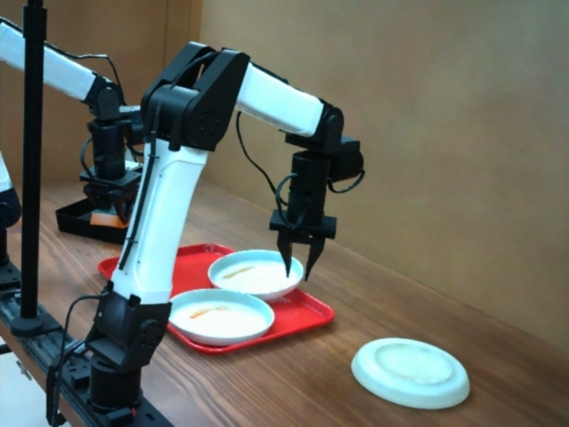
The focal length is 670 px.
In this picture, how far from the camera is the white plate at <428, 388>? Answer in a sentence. The depth is 0.98 m.
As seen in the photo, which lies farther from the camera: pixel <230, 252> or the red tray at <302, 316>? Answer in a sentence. That's pixel <230, 252>.
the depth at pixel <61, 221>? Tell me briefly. Roughly 1.47 m.
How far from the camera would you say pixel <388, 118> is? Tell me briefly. Approximately 1.47 m.
